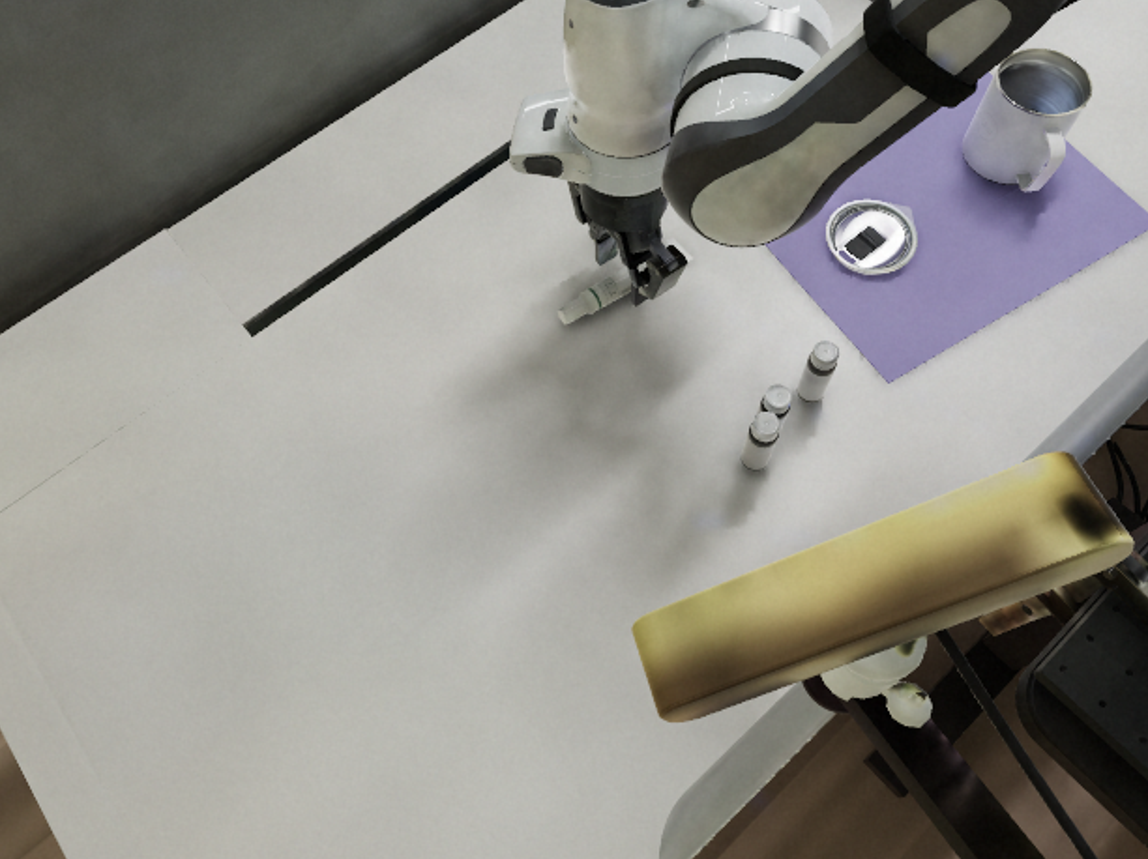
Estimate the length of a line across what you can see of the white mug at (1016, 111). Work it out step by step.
Physical span ≈ 8.3 cm
Edge pixels: (983, 95), (1065, 136)
Span in pixels = √((1065 − 983)² + (136 − 95)²) = 92 px
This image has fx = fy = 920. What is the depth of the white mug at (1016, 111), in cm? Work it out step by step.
Depth = focal length × physical span ÷ span in pixels = 920 × 8.3 ÷ 92 = 83.0 cm
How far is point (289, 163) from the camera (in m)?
0.992
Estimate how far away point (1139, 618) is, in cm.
62.7
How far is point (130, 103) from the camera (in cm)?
86.1
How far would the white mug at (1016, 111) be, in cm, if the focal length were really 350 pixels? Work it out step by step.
Depth = focal length × physical span ÷ span in pixels = 350 × 8.3 ÷ 92 = 31.6 cm
